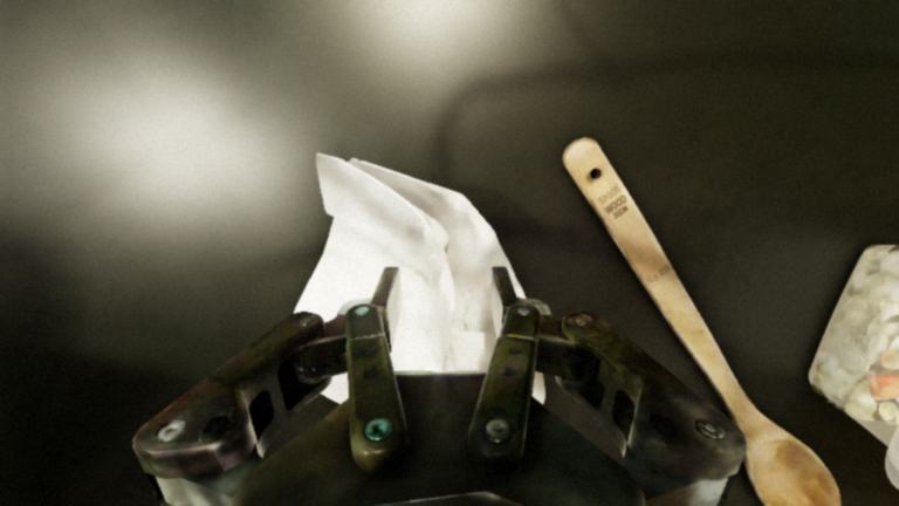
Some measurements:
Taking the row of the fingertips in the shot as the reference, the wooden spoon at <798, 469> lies below it.
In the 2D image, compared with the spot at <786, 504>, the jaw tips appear higher.
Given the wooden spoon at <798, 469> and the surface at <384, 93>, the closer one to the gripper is the surface at <384, 93>.
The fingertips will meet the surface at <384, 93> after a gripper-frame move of 32 mm to the left, 85 mm up and 56 mm forward.
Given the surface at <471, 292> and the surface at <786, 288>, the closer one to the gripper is the surface at <471, 292>.
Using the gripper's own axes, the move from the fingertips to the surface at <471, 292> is 14 mm to the right, 20 mm down and 28 mm forward.
